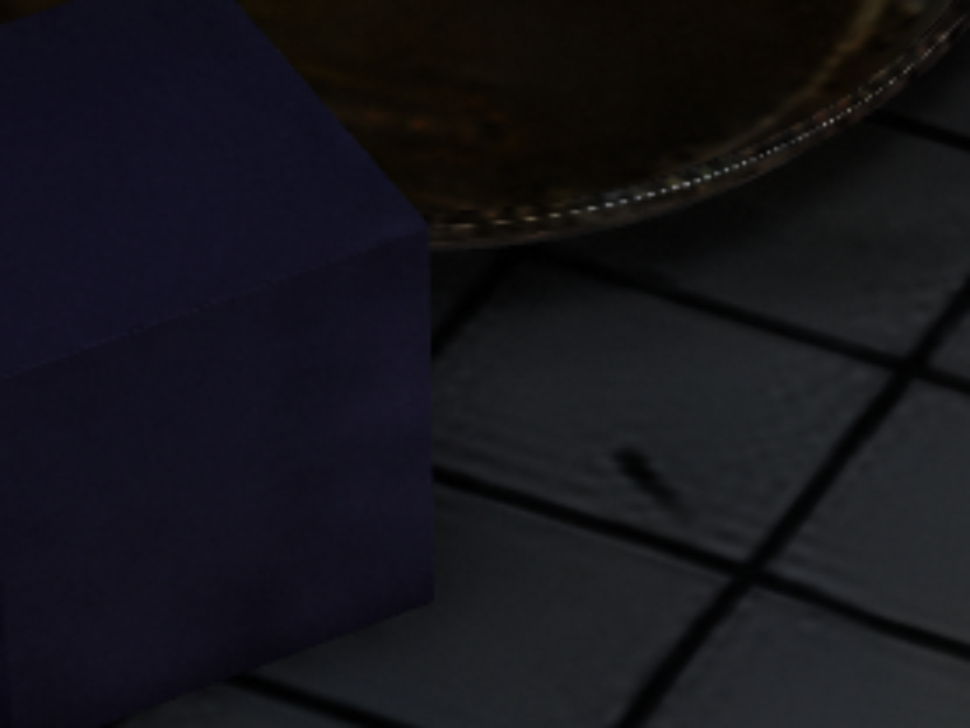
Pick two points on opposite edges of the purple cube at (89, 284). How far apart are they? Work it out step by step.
Real size ~ 7.2 cm
Edges: (3, 25), (222, 681)
Size in the image = sqrt((222 - 3)**2 + (681 - 25)**2) = 692 px
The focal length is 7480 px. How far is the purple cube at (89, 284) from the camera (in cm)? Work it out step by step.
Depth = focal length * real size / size in the image = 7480 * 7.2 / 692 = 77.8 cm
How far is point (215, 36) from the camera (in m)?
0.78
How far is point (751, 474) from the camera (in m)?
0.81
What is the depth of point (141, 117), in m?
0.77
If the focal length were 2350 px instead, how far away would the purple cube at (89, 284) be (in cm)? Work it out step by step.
Depth = focal length * real size / size in the image = 2350 * 7.2 / 692 = 24.5 cm
